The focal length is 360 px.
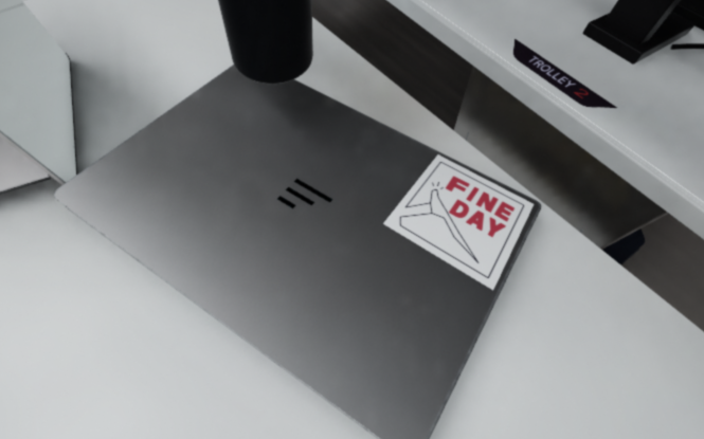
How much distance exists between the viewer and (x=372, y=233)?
27.5 centimetres

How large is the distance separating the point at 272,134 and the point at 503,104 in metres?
0.482

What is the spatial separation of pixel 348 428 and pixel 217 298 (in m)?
0.120

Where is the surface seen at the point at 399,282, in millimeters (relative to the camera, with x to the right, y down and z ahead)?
(33, 47, 253)

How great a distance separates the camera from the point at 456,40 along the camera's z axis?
0.508 meters

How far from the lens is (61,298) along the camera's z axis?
0.249 metres

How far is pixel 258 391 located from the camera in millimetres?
225

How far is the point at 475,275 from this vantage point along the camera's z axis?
0.262 m

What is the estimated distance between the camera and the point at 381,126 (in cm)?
34.3

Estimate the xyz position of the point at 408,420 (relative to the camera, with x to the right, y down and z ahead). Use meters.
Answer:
(0.032, 0.120, 0.202)

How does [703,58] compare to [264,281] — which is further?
[703,58]

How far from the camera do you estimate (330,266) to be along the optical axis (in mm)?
256

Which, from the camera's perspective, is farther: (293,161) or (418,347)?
(293,161)

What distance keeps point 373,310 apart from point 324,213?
0.086 meters

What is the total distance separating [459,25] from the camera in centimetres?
50.1

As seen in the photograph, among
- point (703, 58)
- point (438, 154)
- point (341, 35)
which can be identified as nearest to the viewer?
point (438, 154)

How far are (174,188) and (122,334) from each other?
0.115m

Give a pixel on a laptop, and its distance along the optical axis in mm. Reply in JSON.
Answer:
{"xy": [271, 254], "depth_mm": 257}
